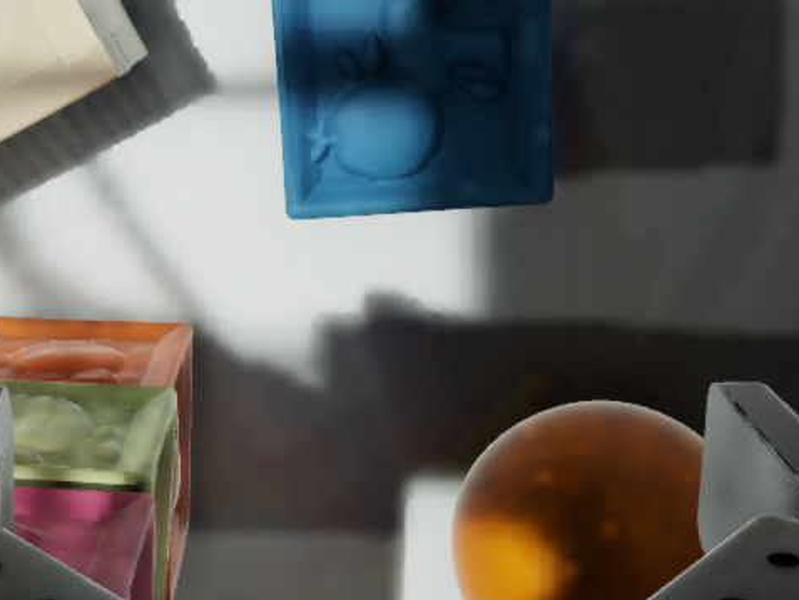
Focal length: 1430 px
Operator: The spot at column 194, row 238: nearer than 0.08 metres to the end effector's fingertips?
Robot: no
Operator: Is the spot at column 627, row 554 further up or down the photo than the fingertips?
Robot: down
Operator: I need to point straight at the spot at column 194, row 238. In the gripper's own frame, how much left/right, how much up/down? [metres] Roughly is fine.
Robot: left: 0.03 metres and down: 0.01 metres
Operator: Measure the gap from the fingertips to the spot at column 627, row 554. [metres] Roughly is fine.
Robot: about 0.12 metres
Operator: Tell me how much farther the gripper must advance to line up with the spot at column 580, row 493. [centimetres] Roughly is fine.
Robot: about 10 centimetres
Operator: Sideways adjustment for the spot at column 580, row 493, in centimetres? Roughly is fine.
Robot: right: 5 centimetres
